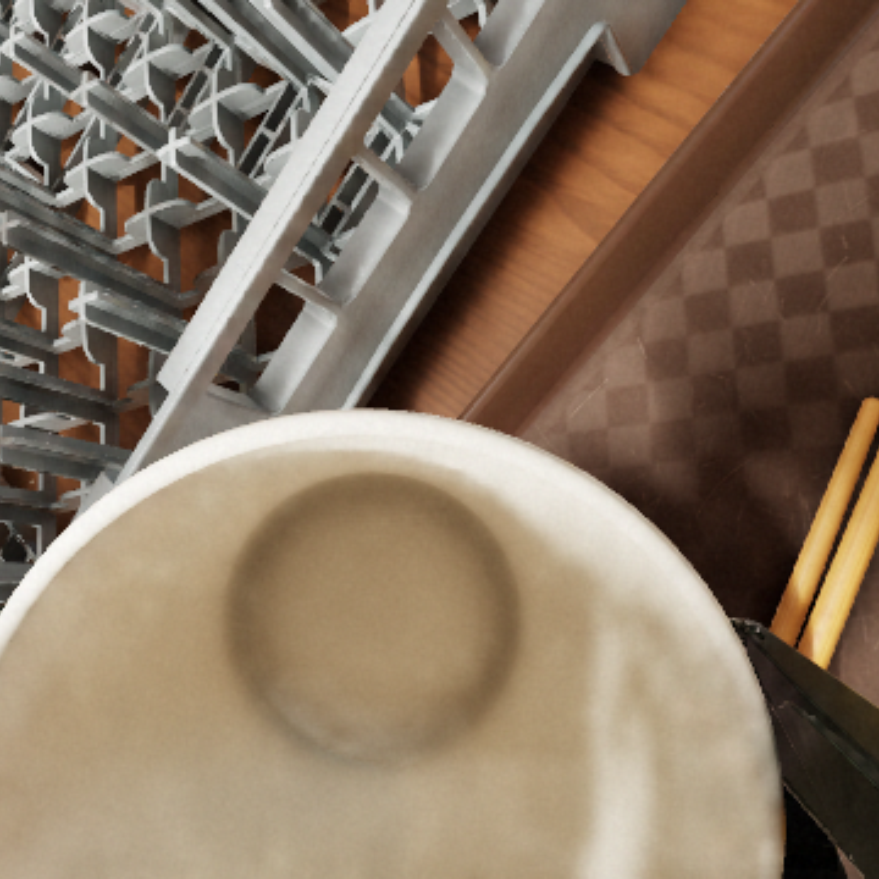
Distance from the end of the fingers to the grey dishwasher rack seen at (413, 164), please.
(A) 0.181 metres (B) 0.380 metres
(A)
